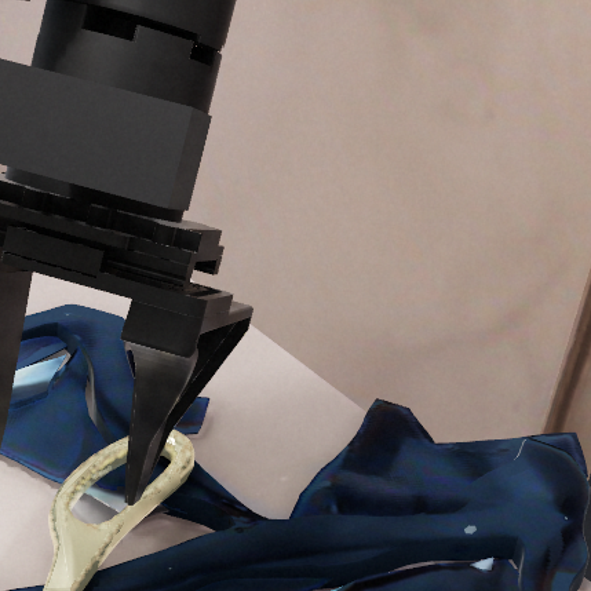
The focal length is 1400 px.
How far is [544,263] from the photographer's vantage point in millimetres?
1571

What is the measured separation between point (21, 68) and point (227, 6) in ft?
0.338

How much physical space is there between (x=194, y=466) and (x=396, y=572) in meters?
0.097

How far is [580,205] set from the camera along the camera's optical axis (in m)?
1.520

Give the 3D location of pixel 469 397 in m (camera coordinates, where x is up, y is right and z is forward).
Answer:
(-0.124, 0.210, 1.699)

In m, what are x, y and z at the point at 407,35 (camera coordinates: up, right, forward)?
(0.299, 0.128, 1.635)

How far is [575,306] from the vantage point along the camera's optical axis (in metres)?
1.556

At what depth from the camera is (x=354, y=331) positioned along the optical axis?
1.811m

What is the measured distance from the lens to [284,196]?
1.844 metres

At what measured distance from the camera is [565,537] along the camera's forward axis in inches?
22.53

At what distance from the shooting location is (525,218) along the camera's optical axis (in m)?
1.576

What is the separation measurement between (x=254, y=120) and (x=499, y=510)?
4.312 feet

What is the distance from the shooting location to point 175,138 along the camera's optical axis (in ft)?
1.113

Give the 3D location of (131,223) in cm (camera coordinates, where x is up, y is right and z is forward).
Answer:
(2.1, -4.7, 40.5)

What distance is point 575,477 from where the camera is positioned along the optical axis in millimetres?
608
